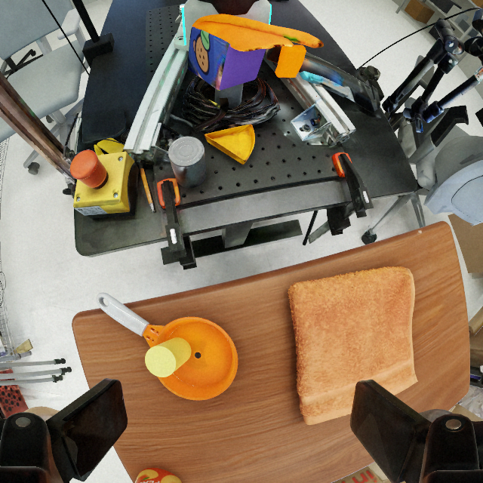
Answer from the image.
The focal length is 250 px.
1. remaining TCP advance to the orange folded towel at (336, 327)?
171 mm
2. Depth estimate for the yellow block at (173, 358), please.
191 mm
3. what correction lines the end effector up with the purple box at (210, 53)? horizontal and vertical
Left: 36 mm, then up: 303 mm
4. Give the two-axis move, ignoring depth, that centers the gripper on the emergency stop button at (118, 176).
Left: 153 mm, then up: 168 mm
5. For alignment with the yellow block at (173, 358), is a left correction of the hand required? True or false?
True
